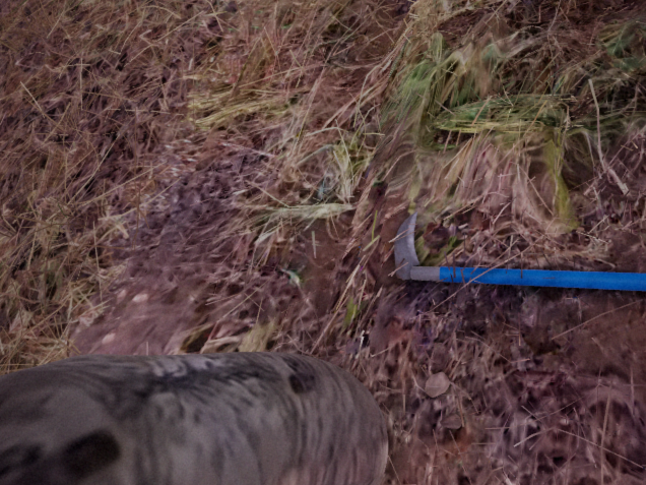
<question>what depth is pixel (109, 32) at
[inches] No need to be exact. Tell me briefly.</question>
<answer>Along the camera's viewing axis, pixel (109, 32) is 59 inches out.</answer>
<question>Estimate depth: pixel (330, 422). [inches] No need to be exact. Tell me briefly.</question>
<answer>From the lens, pixel (330, 422) is about 20 inches away.</answer>
<question>Work out which of pixel (334, 308) and pixel (141, 54) is closer to the camera. Answer in a sentence.</question>
<answer>Measured from the camera, the closer of pixel (334, 308) and pixel (141, 54) is pixel (334, 308).</answer>
<question>distance from camera to pixel (205, 417), in inches? No need to be exact. Tell me briefly.</question>
<answer>The camera's distance to pixel (205, 417) comes out to 16 inches.</answer>
<question>Guess how far pixel (252, 144) is from the lens. [inches] No need to be exact. Tell me briefly.</question>
<answer>The depth of pixel (252, 144) is 46 inches.</answer>
<question>If you measured straight from pixel (141, 54) to pixel (252, 144) with a ruler, what would you get, in inches? No need to be exact. Tell me briefly.</question>
<answer>The straight-line distance between pixel (141, 54) and pixel (252, 144) is 21 inches.</answer>
